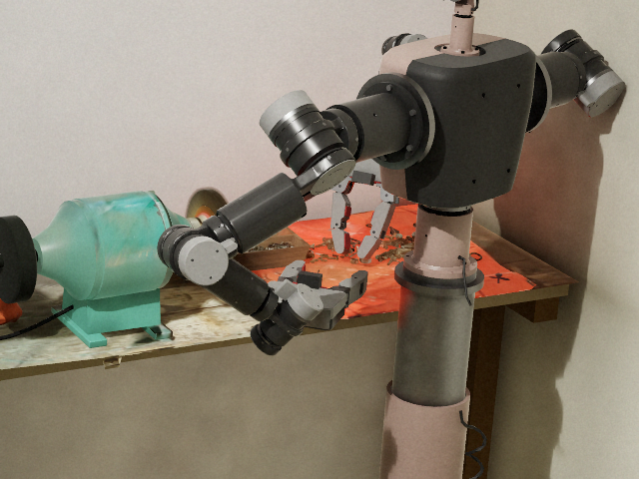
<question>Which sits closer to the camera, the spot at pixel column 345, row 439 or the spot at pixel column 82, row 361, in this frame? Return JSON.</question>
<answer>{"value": "spot at pixel column 82, row 361"}</answer>
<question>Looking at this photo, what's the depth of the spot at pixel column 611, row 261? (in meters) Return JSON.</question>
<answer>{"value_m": 3.89}</answer>
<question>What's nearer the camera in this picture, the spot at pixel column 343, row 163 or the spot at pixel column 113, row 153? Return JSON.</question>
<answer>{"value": "spot at pixel column 343, row 163"}</answer>
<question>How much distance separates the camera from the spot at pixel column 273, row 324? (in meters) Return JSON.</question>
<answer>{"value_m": 3.28}</answer>
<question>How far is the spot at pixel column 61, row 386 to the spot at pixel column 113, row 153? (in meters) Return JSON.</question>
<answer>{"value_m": 0.50}</answer>
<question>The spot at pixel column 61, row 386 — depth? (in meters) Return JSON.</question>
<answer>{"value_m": 4.08}</answer>
